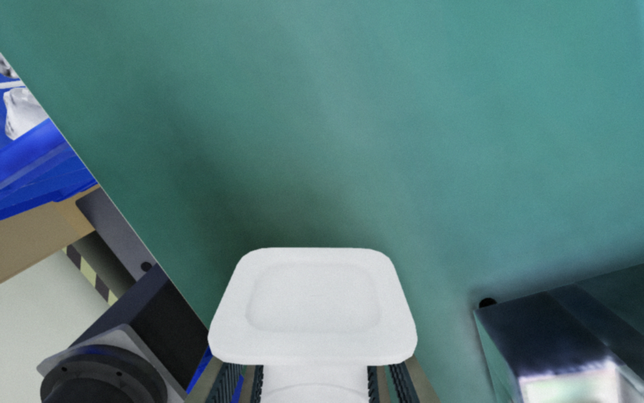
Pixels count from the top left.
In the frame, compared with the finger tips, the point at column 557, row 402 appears lower.
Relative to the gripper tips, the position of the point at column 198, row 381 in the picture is lower.
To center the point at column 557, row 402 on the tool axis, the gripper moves 0.154 m right and 0.055 m down.
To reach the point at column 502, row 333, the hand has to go right.
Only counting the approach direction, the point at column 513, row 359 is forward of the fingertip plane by 0.027 m.
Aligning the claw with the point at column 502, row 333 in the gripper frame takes 0.138 m right and 0.031 m down.
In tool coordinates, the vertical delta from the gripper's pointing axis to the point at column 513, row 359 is 0.036 m down.
